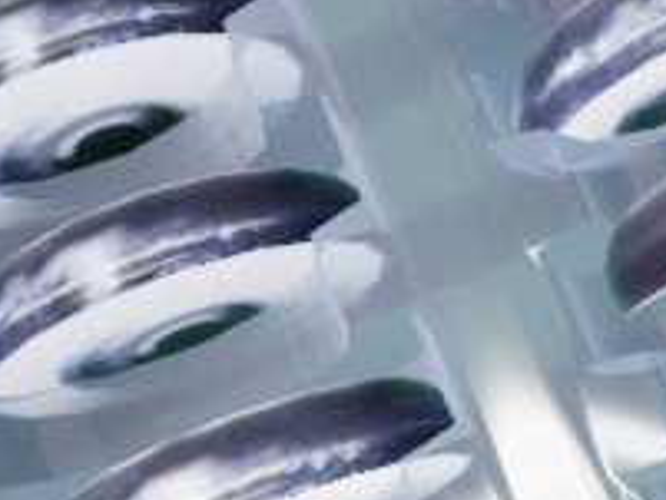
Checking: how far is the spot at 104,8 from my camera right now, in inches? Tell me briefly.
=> Close to 5.6 inches.
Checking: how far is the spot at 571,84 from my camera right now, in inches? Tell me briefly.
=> Close to 5.3 inches.
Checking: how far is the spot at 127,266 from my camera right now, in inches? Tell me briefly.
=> Close to 5.4 inches.
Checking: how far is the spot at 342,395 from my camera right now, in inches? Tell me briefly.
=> Close to 5.5 inches.
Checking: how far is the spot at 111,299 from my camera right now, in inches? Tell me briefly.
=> Close to 5.4 inches.
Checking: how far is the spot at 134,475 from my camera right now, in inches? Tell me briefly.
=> Close to 5.4 inches.
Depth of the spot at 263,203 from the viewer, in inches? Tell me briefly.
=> 5.5 inches from the camera.
